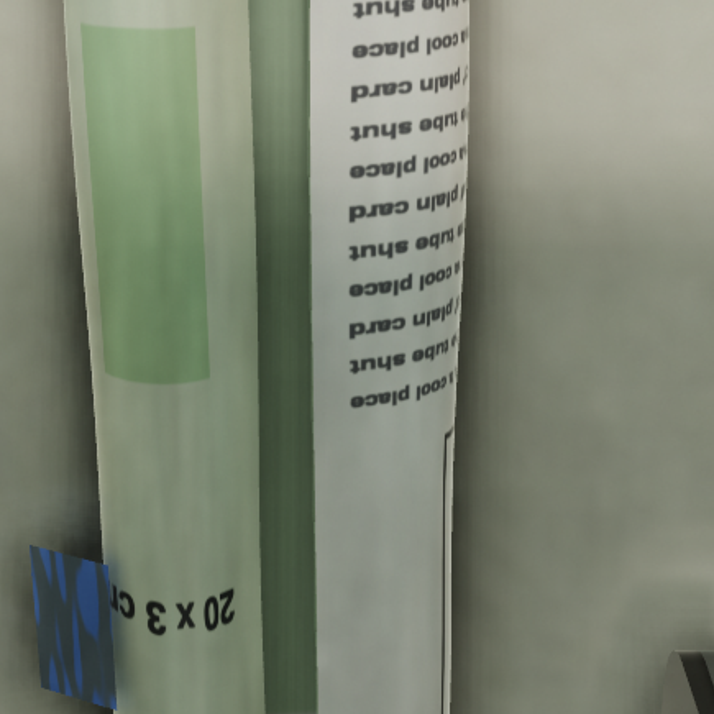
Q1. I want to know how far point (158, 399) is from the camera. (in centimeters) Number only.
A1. 12.1

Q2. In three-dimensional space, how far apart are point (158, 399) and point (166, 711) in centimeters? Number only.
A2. 2.5

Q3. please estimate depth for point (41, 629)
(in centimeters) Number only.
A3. 13.4

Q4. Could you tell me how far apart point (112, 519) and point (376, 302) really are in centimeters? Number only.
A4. 2.6

